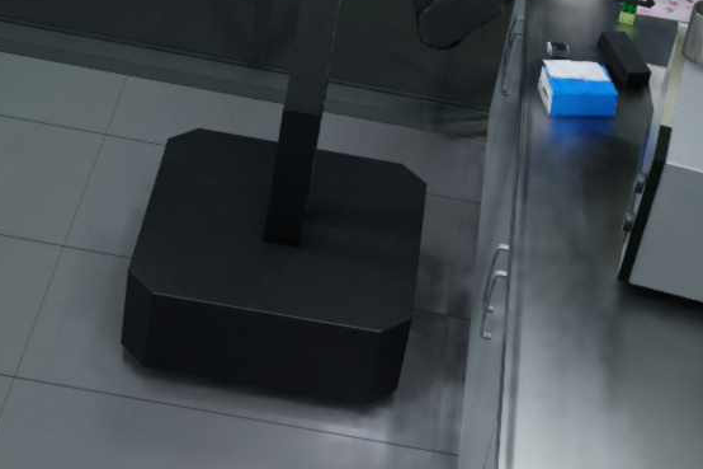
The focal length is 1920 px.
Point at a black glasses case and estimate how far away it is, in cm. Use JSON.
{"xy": [633, 70], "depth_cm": 390.9}
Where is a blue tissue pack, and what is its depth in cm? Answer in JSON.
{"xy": [560, 83], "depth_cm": 378.3}
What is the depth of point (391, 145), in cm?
499.3
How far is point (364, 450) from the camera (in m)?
4.08
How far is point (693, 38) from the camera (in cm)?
343.2
